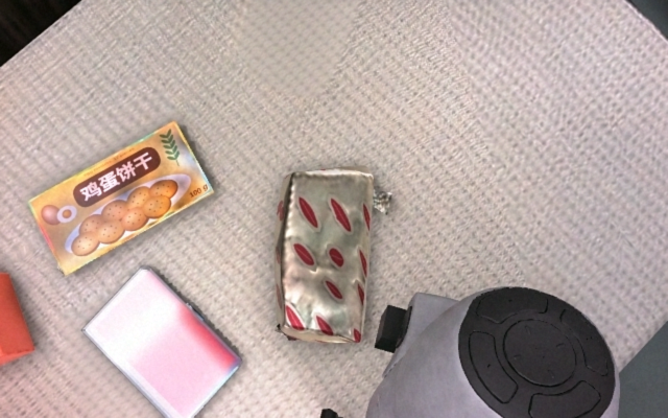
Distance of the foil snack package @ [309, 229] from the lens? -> Approximately 23.2 inches.
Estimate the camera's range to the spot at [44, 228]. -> Close to 23.4 inches.
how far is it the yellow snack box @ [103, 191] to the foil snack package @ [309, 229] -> Somewhere around 7.4 inches.
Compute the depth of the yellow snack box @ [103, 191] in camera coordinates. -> 23.8 inches or so.
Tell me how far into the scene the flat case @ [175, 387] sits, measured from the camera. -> That's 23.1 inches.
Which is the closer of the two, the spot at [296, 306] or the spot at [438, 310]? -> Looks like the spot at [438, 310].
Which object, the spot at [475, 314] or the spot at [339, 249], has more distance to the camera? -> the spot at [339, 249]
